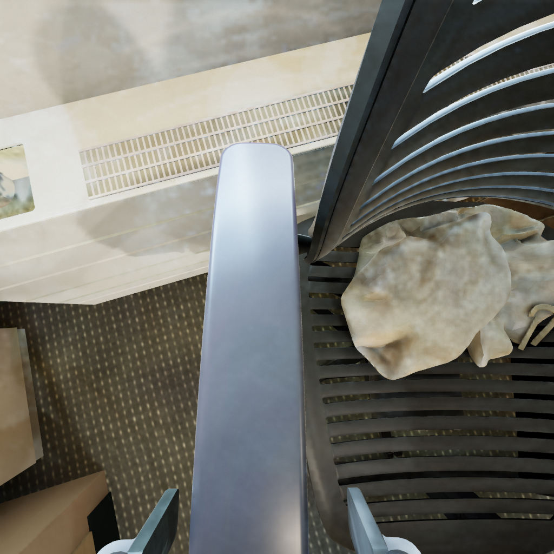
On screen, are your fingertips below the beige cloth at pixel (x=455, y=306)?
Yes
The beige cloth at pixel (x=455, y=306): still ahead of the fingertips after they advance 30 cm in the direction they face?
No
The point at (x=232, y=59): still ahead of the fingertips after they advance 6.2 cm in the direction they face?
Yes
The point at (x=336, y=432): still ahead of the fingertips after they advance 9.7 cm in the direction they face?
Yes
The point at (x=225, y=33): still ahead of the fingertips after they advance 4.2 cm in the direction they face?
Yes
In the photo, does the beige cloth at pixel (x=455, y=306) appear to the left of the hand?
No
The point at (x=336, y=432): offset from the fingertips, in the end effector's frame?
Right by 8.9 cm, down by 6.3 cm, forward by 22.5 cm
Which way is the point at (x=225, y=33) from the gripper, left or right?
Left
